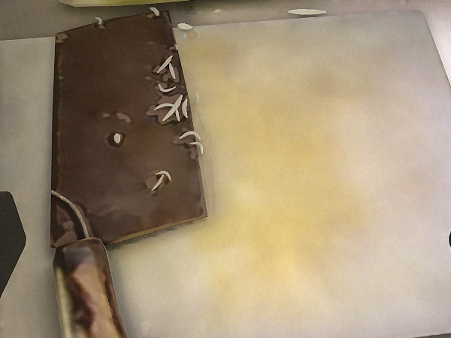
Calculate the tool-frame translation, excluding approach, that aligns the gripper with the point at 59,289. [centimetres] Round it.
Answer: left: 12 centimetres; down: 12 centimetres
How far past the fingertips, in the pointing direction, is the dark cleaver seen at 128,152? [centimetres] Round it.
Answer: 19 centimetres
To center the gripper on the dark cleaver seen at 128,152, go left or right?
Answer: left
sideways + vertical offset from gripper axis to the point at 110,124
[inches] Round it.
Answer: left: 4 inches; down: 2 inches
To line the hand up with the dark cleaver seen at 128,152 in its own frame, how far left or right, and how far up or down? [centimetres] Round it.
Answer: left: 9 centimetres; down: 7 centimetres
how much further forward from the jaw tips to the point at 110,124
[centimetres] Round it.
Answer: 20 centimetres
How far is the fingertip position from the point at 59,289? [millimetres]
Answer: 198 millimetres
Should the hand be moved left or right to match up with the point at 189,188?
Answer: left
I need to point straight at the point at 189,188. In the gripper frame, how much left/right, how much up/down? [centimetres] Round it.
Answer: left: 4 centimetres; down: 9 centimetres
